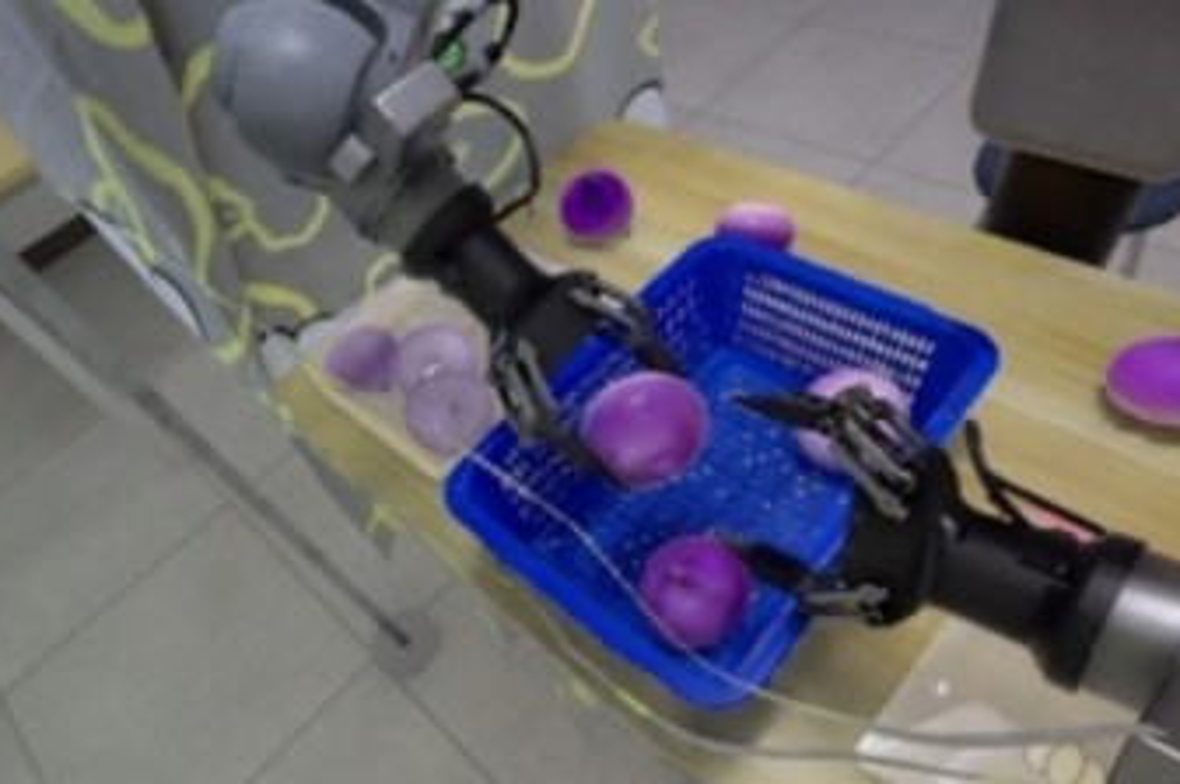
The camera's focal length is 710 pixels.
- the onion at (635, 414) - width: 2.8 inches.
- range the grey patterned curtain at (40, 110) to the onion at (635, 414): 16.9 inches.
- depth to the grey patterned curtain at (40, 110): 17.9 inches.
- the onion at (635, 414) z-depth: 16.3 inches.
